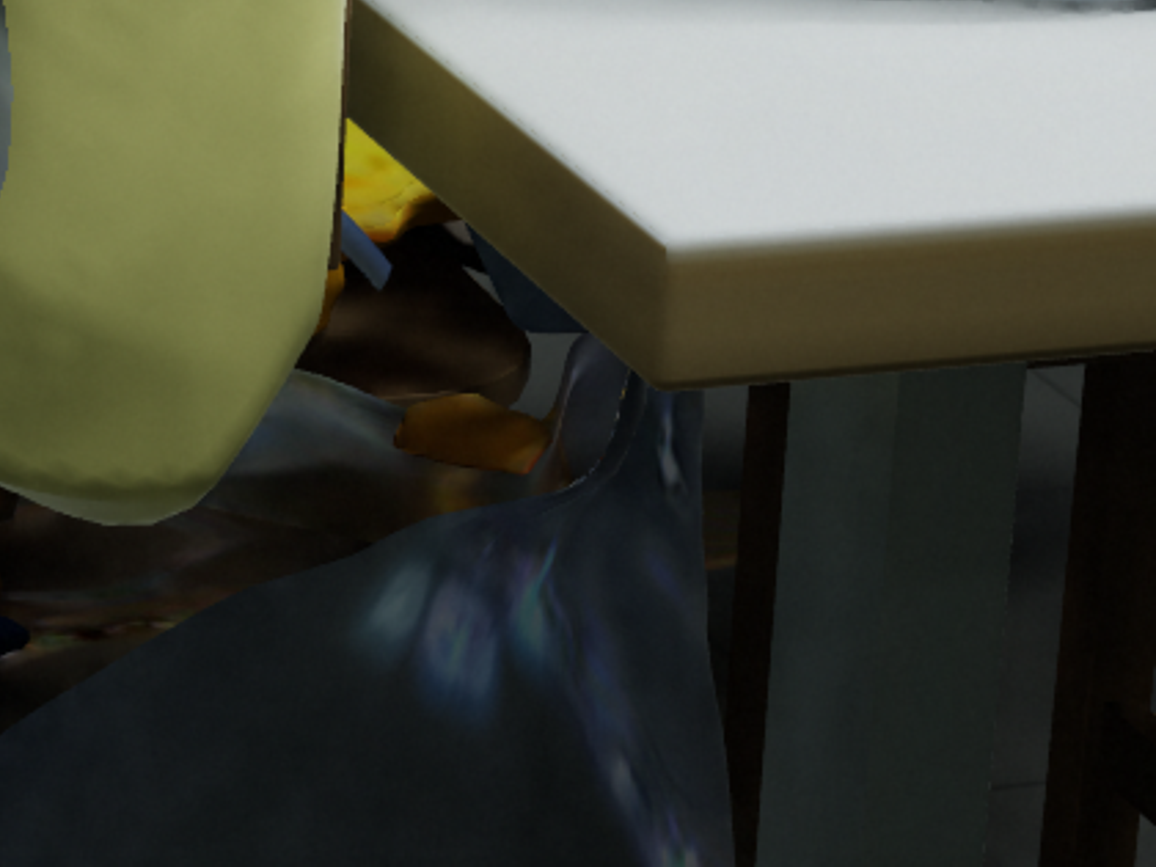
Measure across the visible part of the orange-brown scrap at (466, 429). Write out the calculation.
True size ~ 5.9 cm
Edge pixels: (404, 417), (547, 446)
Size in the image = sqrt((547 - 404)**2 + (446 - 417)**2) = 146 px
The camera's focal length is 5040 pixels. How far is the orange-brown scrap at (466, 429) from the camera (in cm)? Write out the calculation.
Depth = focal length * true size / size in the image = 5040 * 5.9 / 146 = 203.7 cm
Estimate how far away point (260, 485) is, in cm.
201.8
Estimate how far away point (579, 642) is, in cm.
180.8
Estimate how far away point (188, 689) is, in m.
1.722
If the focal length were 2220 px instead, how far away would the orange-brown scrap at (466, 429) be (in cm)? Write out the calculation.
Depth = focal length * true size / size in the image = 2220 * 5.9 / 146 = 89.7 cm
